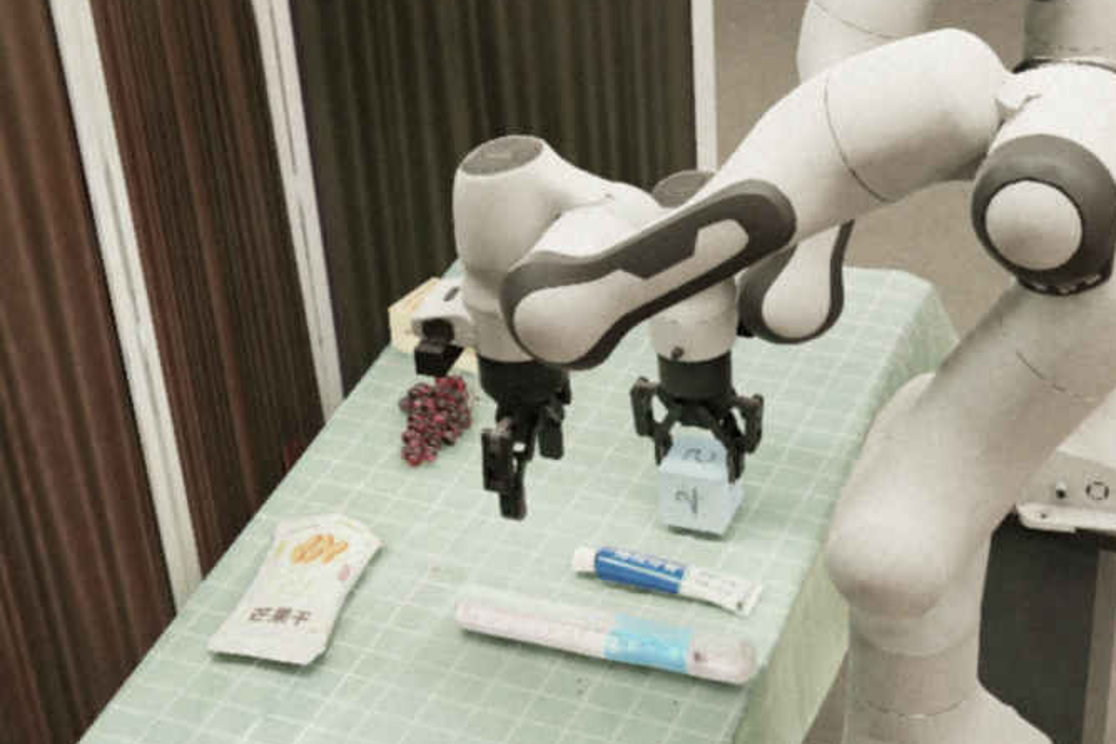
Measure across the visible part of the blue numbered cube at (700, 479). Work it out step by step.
Physical size ~ 9.6 cm
Opposite edges: (691, 528), (708, 438)
Size in the image = sqrt((708 - 691)**2 + (528 - 438)**2) = 92 px
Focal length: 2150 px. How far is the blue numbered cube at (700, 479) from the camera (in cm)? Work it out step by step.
Distance from the camera = focal length * physical size / size in the image = 2150 * 9.6 / 92 = 224.3 cm
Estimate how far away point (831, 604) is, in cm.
229.8
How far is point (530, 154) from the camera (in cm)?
170.8
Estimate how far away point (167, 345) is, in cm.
243.5
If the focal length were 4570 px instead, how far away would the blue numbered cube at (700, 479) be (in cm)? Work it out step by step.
Distance from the camera = focal length * physical size / size in the image = 4570 * 9.6 / 92 = 476.9 cm
